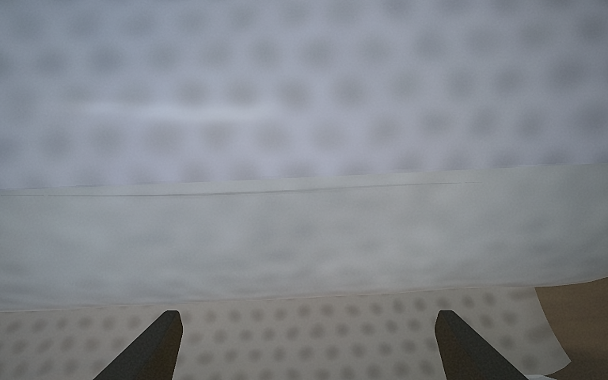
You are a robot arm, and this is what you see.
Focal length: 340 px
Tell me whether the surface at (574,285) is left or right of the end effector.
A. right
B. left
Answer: A. right
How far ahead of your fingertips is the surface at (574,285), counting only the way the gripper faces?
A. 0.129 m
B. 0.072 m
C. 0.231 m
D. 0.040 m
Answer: D. 0.040 m
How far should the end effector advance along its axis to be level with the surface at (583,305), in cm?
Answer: 3.3 cm
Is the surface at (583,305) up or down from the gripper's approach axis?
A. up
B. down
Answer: B. down
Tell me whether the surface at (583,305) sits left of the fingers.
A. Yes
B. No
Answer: B. No
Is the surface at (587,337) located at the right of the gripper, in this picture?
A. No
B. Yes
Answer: B. Yes
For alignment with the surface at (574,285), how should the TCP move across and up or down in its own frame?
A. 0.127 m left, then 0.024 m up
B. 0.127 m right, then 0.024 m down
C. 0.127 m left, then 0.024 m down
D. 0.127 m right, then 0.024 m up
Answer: B. 0.127 m right, then 0.024 m down
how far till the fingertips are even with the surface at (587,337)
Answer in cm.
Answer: 2.2 cm
